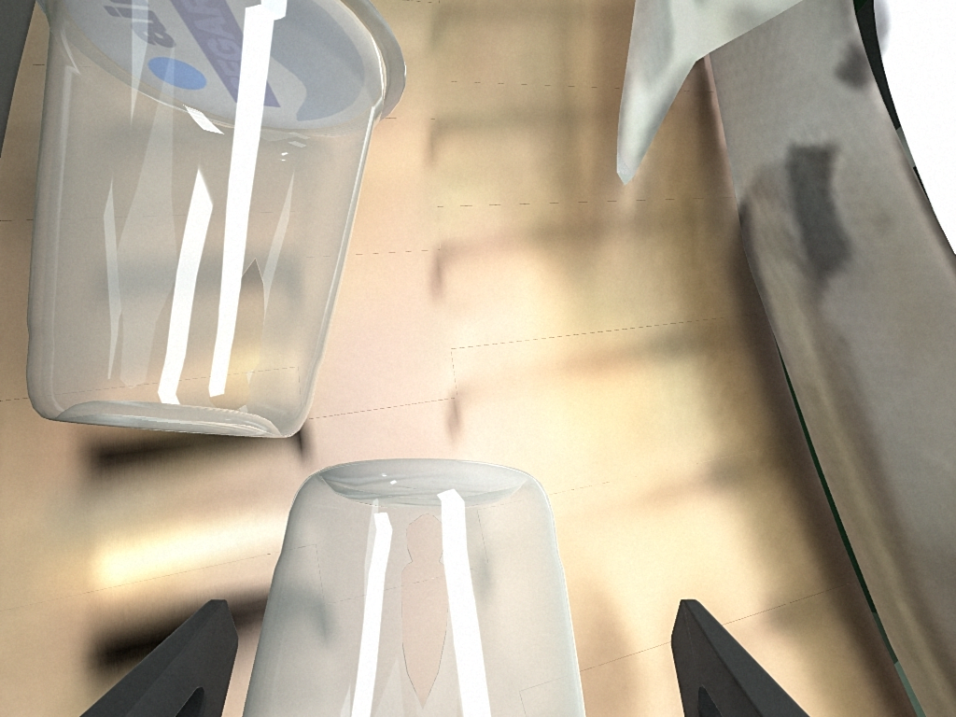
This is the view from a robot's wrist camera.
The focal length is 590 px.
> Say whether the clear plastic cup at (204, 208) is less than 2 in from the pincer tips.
no
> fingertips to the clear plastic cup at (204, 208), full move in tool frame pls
1.6 in to the left, then 3.1 in up, then 0.7 in forward
